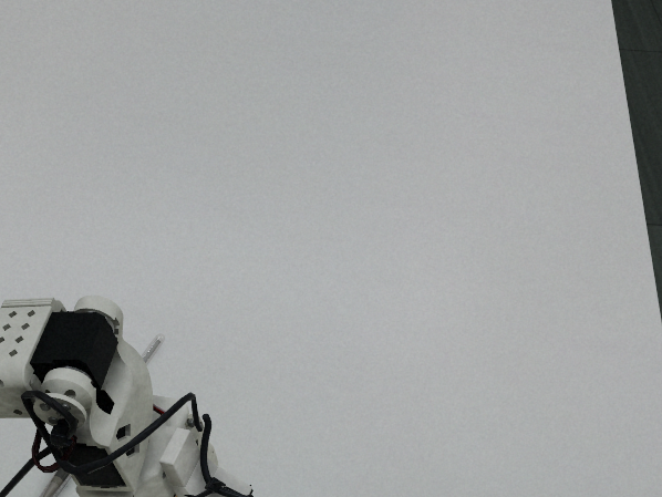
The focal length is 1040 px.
Order pixel x=366, y=348 and pixel x=120, y=26 by distance to the camera: which is closest?
A) pixel x=366, y=348
B) pixel x=120, y=26
A
Measure how far pixel x=226, y=277 and pixel x=124, y=416 are from each other.
A) 72.4 centimetres
B) 41.2 centimetres
C) 23.4 centimetres
B
Compute the depth of pixel x=226, y=277 in camera coordinates.
A) 421.6 centimetres
B) 89.7 centimetres
C) 194.5 centimetres
B
What is the depth value of pixel x=124, y=416?
A) 48.9 centimetres
B) 33.1 centimetres
A
